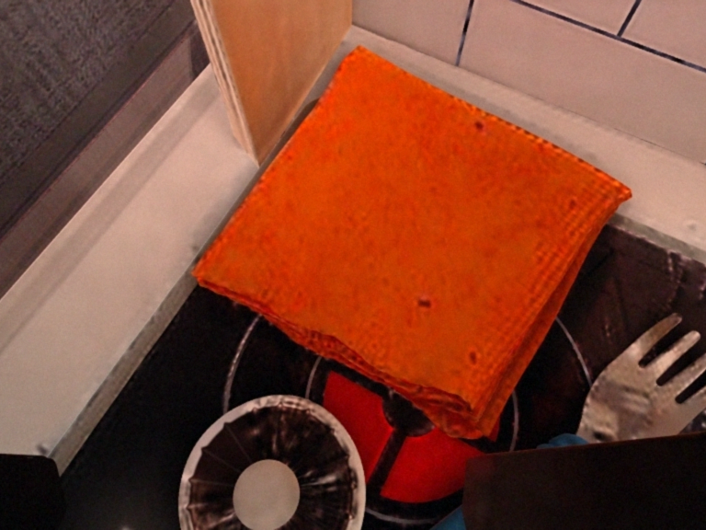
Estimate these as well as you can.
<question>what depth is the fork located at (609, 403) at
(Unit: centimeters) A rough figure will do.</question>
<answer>15</answer>
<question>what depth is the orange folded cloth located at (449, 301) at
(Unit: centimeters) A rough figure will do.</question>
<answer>16</answer>
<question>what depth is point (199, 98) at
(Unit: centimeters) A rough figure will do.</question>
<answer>21</answer>
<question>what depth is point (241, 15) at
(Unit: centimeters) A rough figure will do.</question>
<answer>15</answer>
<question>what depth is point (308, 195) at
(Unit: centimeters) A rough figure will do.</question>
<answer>18</answer>
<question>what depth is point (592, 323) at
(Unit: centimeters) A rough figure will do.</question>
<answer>17</answer>
